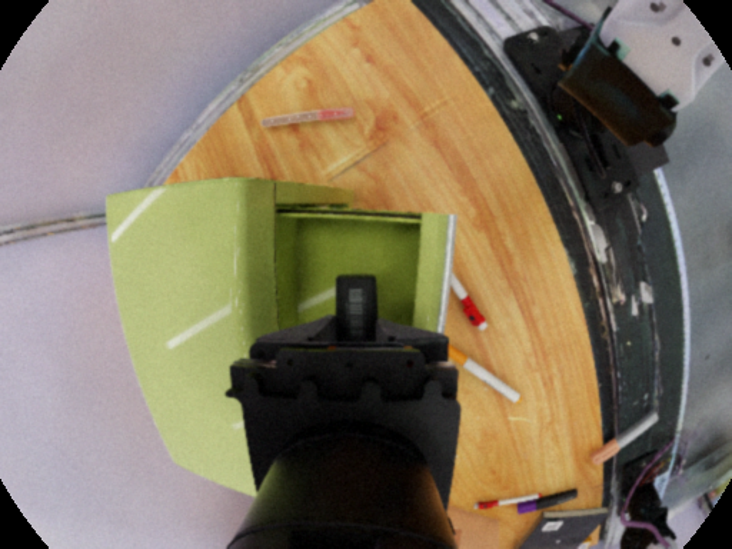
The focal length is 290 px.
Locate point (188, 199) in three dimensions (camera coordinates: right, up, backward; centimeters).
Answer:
(-10.3, 4.3, -14.1)

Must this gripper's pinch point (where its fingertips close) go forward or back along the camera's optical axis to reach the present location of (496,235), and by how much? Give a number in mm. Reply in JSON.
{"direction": "forward", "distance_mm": 81}

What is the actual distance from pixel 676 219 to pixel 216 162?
23.52 inches

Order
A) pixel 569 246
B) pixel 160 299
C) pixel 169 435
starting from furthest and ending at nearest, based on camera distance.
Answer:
1. pixel 569 246
2. pixel 169 435
3. pixel 160 299

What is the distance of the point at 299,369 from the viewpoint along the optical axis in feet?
0.298

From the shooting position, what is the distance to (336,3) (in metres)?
0.287

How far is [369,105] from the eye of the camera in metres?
0.275

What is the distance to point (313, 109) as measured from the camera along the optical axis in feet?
0.963

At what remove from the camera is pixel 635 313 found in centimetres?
22.7

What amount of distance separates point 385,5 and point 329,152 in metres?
0.204

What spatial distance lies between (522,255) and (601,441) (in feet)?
1.034

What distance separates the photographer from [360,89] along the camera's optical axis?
273mm

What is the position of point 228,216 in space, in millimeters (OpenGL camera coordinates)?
(-73, 31, -140)

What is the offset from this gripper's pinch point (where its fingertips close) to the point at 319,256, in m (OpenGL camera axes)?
(-0.033, 0.058, -0.050)

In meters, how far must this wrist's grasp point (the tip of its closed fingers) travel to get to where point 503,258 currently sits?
0.178

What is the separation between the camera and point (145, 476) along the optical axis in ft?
1.090

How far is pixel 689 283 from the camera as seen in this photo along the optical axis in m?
0.190

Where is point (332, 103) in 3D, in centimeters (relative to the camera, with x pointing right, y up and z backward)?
(-3.8, 19.3, -28.6)

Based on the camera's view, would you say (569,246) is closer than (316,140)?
Yes

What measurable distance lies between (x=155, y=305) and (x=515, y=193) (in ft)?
1.065

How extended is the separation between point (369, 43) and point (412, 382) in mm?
341

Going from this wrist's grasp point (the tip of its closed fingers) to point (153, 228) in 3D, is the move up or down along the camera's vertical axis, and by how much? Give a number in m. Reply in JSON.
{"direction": "up", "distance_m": 0.073}

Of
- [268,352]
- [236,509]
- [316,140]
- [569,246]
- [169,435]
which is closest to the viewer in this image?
[268,352]

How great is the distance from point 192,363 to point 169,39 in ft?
1.238

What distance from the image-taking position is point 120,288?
6.58 inches

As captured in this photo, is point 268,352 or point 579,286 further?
point 579,286
